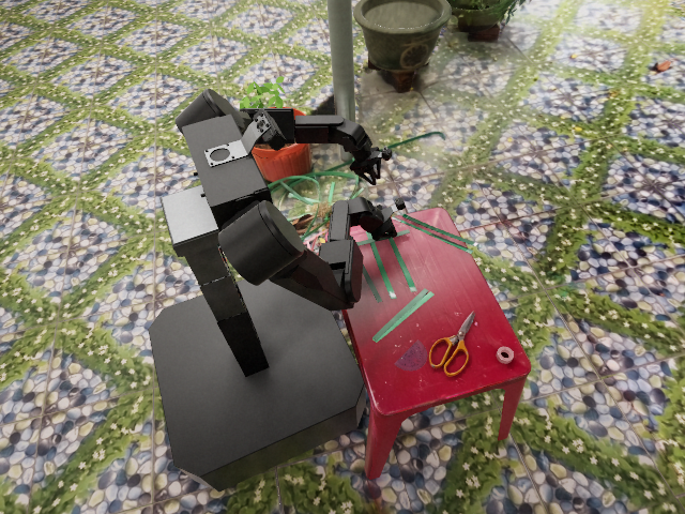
farther from camera (the surface at <272, 178> vs the orange handled scissors at <461, 347>): the surface at <272, 178>
the surface at <323, 379> camera distance: 144 centimeters
closer to viewer the green strip at <406, 307> vs the grey metal pipe at <345, 46>: the green strip
the surface at <288, 366> camera range: 147 centimeters
the purple half round protractor at <417, 350> to the surface at <272, 178> dist: 140 centimeters
the purple half round protractor at <417, 350> or the surface at <265, 86> farther away: the surface at <265, 86>
the surface at <290, 451> distance from lens: 144 centimeters
camera range to the surface at <350, 2>: 182 centimeters
